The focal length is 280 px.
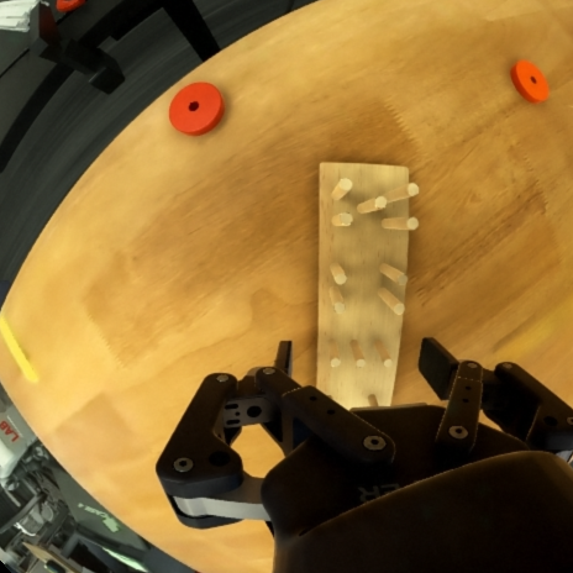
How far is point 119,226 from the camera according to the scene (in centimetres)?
17.6

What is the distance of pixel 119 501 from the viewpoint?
258 millimetres

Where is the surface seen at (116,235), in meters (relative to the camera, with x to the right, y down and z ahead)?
(-0.123, -0.036, 0.177)

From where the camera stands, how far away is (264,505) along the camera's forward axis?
0.056 m

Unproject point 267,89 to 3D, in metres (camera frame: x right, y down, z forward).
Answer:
(-0.013, -0.124, 0.148)

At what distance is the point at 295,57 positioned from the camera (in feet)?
0.464

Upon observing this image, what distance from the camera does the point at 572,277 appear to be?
0.152m

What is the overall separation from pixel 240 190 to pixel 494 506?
0.176 metres

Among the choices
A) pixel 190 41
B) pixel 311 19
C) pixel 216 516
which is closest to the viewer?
pixel 216 516

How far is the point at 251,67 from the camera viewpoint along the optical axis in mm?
145

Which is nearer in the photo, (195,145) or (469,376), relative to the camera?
(469,376)

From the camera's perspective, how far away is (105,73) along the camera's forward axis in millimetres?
165

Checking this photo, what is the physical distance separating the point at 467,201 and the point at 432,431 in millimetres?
147

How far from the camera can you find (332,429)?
7.1 cm

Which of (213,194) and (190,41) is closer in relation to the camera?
(213,194)

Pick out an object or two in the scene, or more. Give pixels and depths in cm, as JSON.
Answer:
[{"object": "wooden peg board", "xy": [357, 248], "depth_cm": 15.5}]

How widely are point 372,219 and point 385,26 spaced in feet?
0.478

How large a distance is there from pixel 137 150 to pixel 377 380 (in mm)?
226
